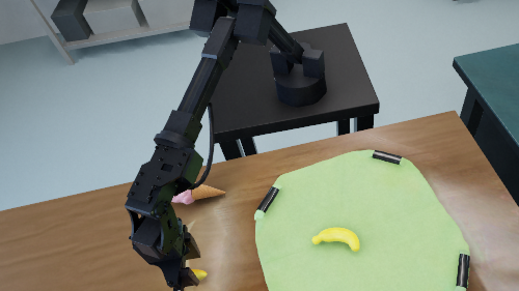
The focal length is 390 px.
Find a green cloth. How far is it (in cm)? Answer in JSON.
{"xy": [391, 215], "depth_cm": 62.6}
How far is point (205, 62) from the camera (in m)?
0.49
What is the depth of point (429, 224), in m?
0.61
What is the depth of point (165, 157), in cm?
43.9
